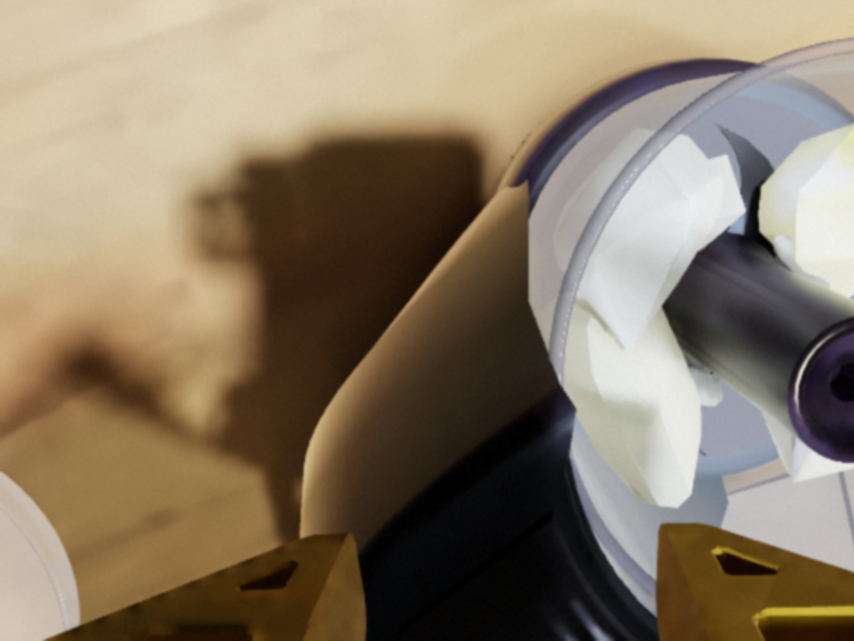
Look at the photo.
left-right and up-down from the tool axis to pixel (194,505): Left: 82 mm and down: 93 mm
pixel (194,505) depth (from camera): 232 mm
